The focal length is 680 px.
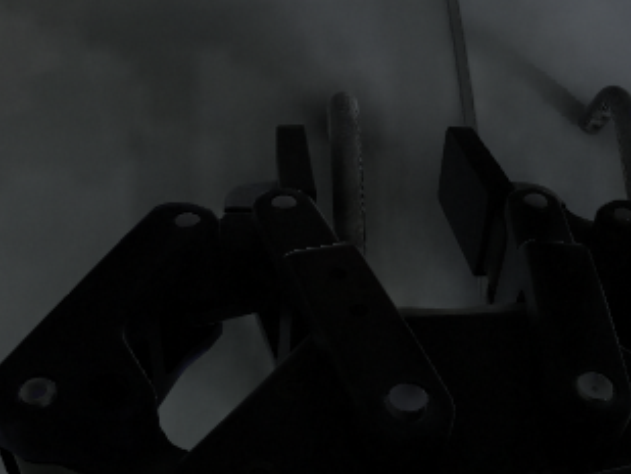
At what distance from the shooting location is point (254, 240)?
0.409 feet

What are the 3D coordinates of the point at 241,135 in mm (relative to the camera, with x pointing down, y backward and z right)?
(-30, -201, -22)

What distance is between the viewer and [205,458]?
7.9cm

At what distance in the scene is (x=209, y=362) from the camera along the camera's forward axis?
18.5 cm

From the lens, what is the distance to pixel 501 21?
20.8 centimetres

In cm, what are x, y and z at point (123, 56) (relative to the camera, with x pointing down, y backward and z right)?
(-5.9, -20.8, -6.2)

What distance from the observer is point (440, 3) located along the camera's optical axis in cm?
21.1

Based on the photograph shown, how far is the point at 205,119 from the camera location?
20.2cm

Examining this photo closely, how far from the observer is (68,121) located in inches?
8.00

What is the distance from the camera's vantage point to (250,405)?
3.47 inches

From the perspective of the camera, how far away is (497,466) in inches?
3.14

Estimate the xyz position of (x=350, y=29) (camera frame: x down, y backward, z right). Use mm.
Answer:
(-66, -209, 12)

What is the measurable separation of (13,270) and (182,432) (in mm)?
72
